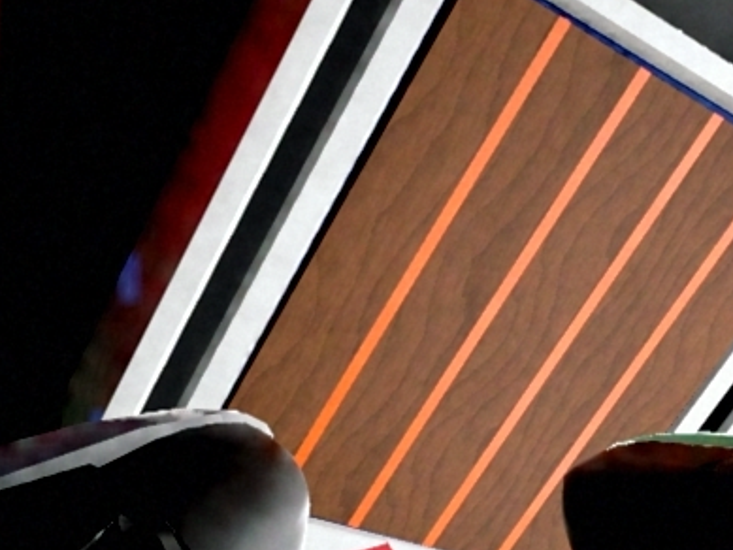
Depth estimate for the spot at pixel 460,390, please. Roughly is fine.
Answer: 23 centimetres
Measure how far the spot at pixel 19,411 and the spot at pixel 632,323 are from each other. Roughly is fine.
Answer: 16 centimetres
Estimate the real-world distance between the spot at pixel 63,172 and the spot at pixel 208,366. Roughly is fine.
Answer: 6 centimetres
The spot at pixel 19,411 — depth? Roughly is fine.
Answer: 26 centimetres
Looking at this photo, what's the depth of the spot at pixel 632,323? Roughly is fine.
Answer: 24 centimetres
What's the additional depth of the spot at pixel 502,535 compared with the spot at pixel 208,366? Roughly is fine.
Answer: 5 centimetres
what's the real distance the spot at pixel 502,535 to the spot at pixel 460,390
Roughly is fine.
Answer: 5 centimetres
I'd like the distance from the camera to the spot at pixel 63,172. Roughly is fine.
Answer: 23 centimetres
